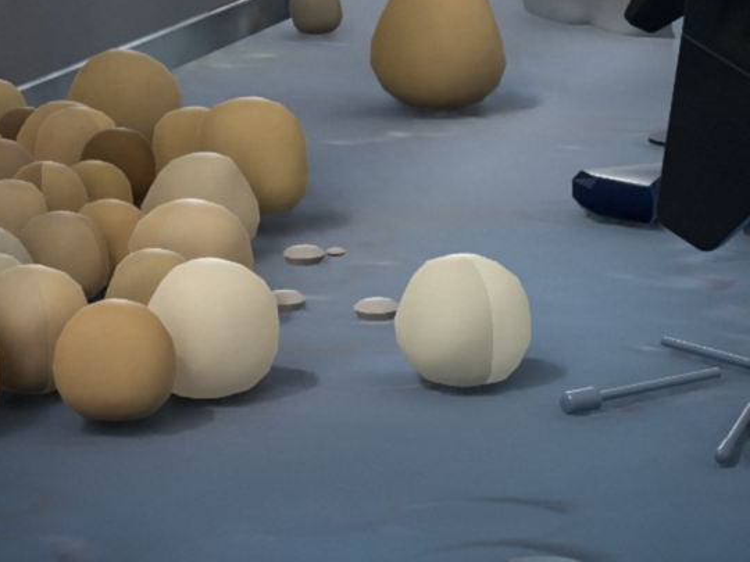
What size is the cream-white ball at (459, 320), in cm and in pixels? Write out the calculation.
Actual size ≈ 3.2 cm
Edges: (394, 320), (530, 320)
Size in the image = 530 − 394 = 136 px
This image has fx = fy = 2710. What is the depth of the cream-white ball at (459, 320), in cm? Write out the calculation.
Depth = focal length × actual size ÷ size in the image = 2710 × 3.2 ÷ 136 = 63.8 cm
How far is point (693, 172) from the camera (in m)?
0.416
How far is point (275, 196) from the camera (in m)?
0.788
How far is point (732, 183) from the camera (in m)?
0.412
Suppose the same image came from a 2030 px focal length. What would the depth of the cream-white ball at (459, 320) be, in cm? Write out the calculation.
Depth = focal length × actual size ÷ size in the image = 2030 × 3.2 ÷ 136 = 47.8 cm
